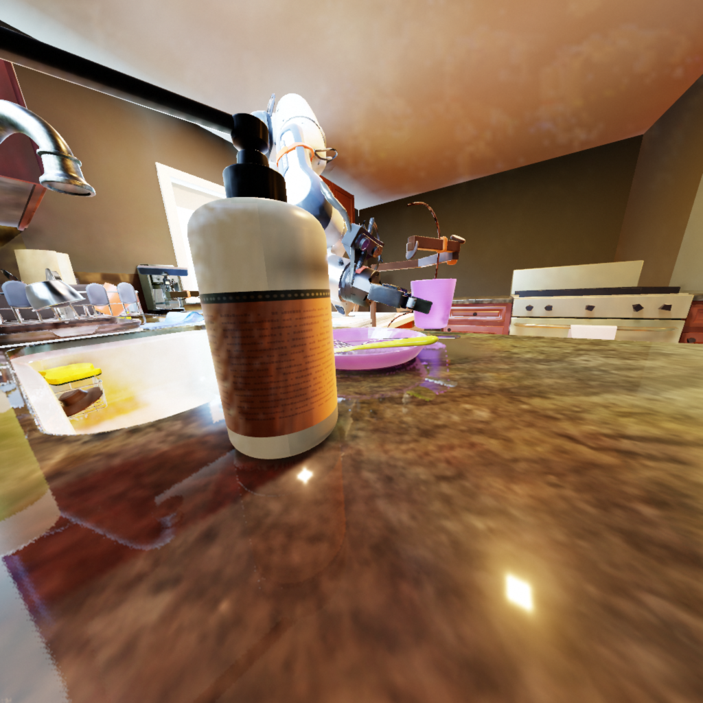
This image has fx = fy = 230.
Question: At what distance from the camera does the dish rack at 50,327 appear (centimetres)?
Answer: approx. 78.0 cm

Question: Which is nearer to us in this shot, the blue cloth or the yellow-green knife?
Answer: the yellow-green knife

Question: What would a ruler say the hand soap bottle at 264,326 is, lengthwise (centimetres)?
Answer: approx. 11.8 cm

